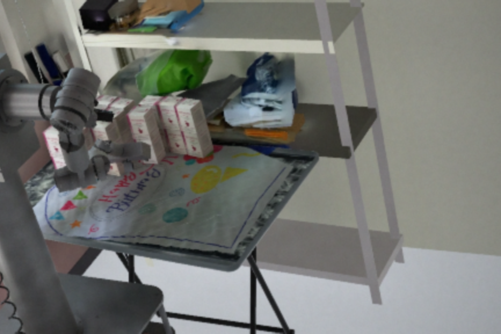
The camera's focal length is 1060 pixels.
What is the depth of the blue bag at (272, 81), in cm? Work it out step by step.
Real span ≈ 18.0 cm
Edge pixels: (243, 81), (295, 81)
Apparent span = 295 - 243 = 52 px
Depth = focal length · real span / apparent span = 1060 · 18.0 / 52 = 366.9 cm
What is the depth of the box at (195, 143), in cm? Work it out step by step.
Real span ≈ 8.6 cm
Edge pixels: (185, 146), (211, 139)
Apparent span = √((211 - 185)² + (146 - 139)²) = 27 px
Depth = focal length · real span / apparent span = 1060 · 8.6 / 27 = 337.6 cm
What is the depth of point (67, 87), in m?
2.613
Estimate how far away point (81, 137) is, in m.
2.704
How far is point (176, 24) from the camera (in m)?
3.500
